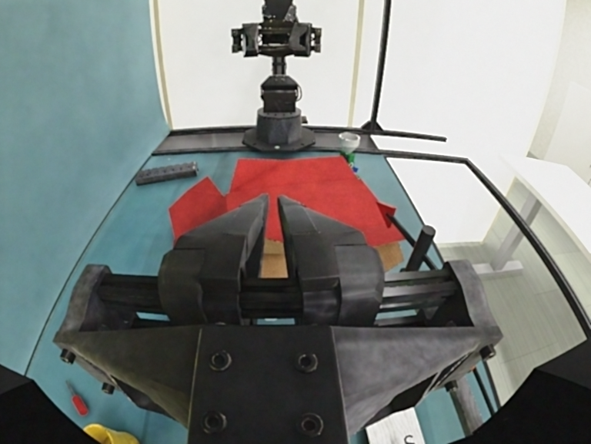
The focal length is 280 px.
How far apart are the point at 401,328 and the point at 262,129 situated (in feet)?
2.346

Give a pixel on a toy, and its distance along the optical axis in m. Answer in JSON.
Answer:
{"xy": [348, 139], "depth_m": 0.626}

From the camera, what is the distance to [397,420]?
0.798 feet

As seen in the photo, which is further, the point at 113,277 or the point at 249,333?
the point at 113,277

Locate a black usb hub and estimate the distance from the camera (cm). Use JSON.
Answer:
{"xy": [185, 171], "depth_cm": 63.9}

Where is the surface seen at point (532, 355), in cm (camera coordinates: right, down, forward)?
(118.2, 66.7, 93.0)

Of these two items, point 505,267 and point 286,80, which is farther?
point 505,267

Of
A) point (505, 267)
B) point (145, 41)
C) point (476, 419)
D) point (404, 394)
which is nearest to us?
point (404, 394)

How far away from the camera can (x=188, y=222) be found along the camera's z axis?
47.0 centimetres

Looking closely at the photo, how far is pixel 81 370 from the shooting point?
275mm

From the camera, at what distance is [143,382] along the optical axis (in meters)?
0.050

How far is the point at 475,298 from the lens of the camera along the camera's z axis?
8.0 centimetres

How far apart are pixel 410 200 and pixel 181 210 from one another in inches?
19.21

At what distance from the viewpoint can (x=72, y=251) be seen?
0.418 metres

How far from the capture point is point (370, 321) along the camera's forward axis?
8.7 centimetres

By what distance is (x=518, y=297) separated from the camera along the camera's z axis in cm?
121.3

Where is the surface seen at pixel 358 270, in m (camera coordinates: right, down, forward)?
(0.019, 0.015, 0.082)

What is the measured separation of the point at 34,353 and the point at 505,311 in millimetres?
1791

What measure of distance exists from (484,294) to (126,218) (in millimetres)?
625
